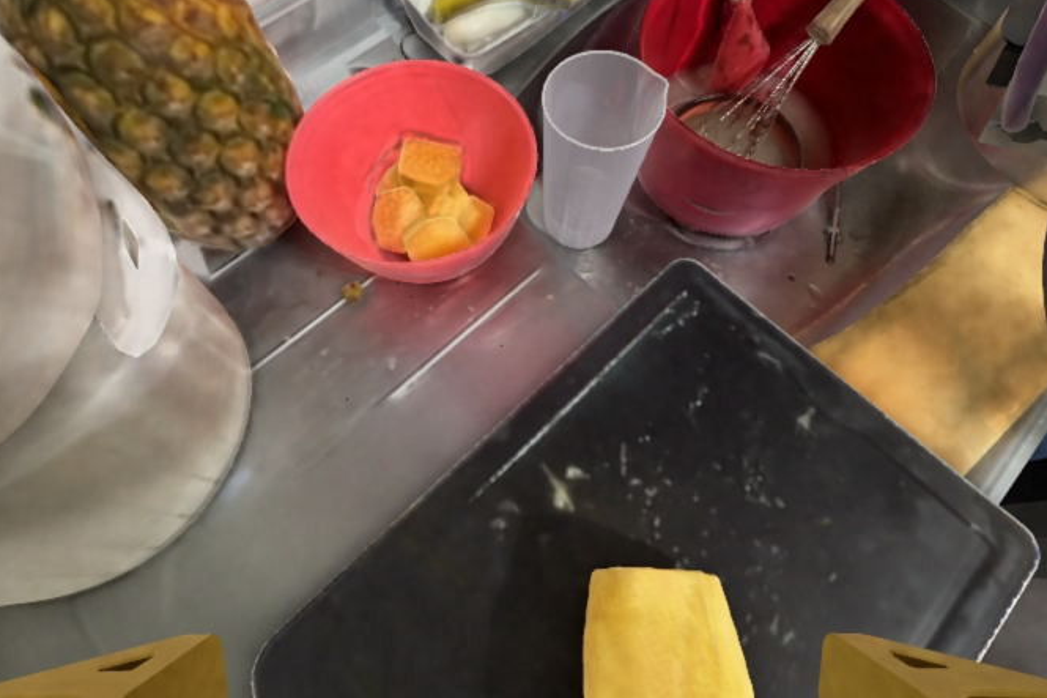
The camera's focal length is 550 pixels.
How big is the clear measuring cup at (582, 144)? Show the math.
Physical span: about 16.0 cm
Endpoints: (546, 225), (625, 53)
Apparent span = sqrt((625 - 546)^2 + (225 - 53)^2) = 189 px
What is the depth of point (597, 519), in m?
0.286
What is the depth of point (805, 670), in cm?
26.0
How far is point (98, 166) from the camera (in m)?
0.226
